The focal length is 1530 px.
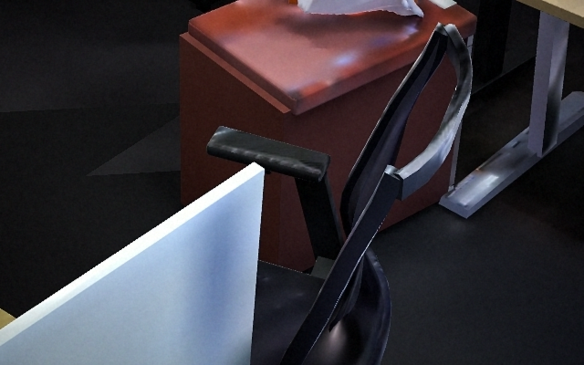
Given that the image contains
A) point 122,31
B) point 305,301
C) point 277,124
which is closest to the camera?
point 305,301

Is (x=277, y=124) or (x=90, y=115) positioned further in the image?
(x=90, y=115)

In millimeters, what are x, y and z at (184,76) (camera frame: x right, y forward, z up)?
(-251, 3588, 249)

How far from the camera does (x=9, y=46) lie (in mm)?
4411

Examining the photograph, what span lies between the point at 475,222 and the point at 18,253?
113.9cm

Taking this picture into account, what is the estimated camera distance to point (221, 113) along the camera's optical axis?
3.52 metres

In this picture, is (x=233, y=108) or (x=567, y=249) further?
(x=567, y=249)

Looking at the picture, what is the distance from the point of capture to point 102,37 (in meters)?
4.47

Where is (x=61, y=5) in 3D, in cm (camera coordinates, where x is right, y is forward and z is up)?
(-69.2, 459.9, 53.3)

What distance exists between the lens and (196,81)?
3.55m

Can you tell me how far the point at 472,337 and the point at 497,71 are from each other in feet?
3.31

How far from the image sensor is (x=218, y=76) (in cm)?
346.6

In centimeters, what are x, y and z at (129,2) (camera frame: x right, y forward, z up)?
(-49.2, 462.6, 54.4)

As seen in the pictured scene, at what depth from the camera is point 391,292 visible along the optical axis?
11.972 ft

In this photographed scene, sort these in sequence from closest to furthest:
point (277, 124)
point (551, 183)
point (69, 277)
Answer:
point (277, 124), point (69, 277), point (551, 183)

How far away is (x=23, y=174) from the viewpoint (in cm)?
395.0

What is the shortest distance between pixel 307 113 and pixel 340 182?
27.3cm

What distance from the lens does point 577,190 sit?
398.6 centimetres

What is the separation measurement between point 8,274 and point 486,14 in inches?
57.48

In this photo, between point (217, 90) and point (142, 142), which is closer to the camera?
point (217, 90)

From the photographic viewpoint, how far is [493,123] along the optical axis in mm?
4204

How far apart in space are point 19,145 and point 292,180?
37.03 inches

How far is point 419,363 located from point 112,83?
1.33 meters
